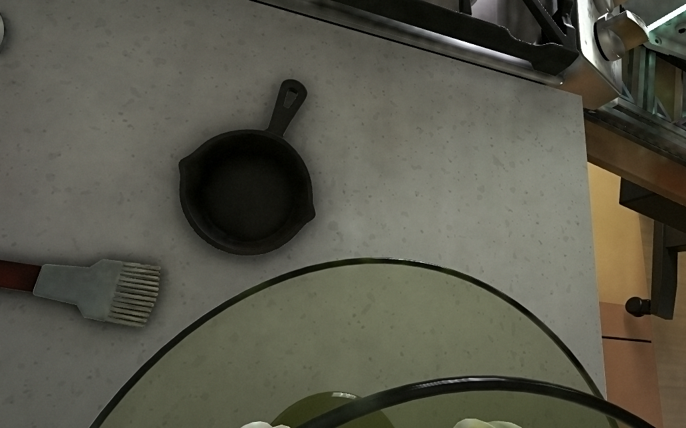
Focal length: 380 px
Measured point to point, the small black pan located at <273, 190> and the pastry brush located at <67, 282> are 14.8 cm apart.
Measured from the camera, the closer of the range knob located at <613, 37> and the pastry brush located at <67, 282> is the pastry brush.
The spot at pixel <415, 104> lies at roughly 35.9 cm from the camera.
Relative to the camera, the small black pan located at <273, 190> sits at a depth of 29.9 cm.
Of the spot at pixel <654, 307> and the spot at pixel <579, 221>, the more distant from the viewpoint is the spot at pixel <654, 307>.
